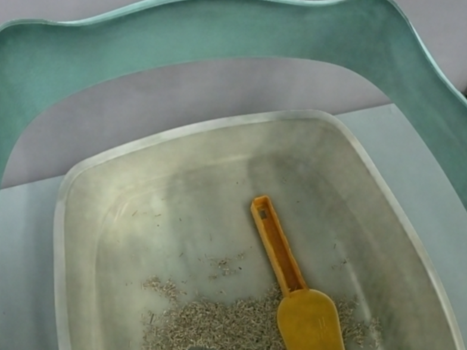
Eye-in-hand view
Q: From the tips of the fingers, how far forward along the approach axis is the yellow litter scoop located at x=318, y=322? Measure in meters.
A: That'd be 0.092 m.
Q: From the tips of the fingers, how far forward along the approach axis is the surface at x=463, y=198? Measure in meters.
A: That'd be 0.064 m.
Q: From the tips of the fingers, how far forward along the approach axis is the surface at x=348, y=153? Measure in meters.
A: That'd be 0.200 m.
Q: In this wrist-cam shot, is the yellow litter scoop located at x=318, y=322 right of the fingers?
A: yes
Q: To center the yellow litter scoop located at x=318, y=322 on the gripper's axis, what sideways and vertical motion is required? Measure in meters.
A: It's 0.096 m to the right and 0.099 m down in the gripper's frame.
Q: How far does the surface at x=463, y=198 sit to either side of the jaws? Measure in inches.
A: 7.4 in to the right or so.
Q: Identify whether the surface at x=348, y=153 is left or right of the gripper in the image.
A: right
